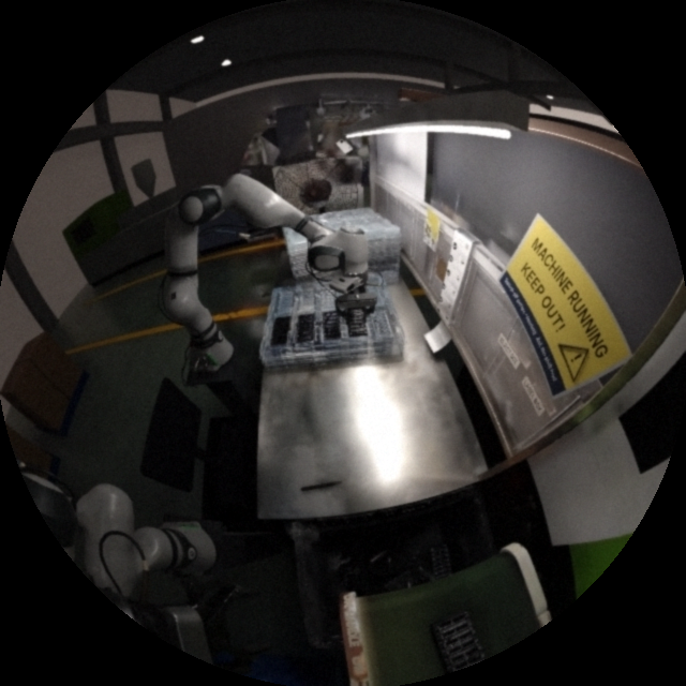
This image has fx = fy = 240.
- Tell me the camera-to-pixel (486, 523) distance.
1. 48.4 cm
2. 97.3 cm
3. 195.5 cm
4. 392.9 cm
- 1
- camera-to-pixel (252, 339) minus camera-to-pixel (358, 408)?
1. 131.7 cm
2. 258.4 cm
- 1
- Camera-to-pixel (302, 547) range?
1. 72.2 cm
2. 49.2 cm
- 2
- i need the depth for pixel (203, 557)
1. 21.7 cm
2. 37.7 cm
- 2
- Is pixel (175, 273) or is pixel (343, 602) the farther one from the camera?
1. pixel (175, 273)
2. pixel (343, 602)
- 1
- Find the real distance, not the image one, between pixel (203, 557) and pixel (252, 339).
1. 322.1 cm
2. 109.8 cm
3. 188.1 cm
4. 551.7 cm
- 3
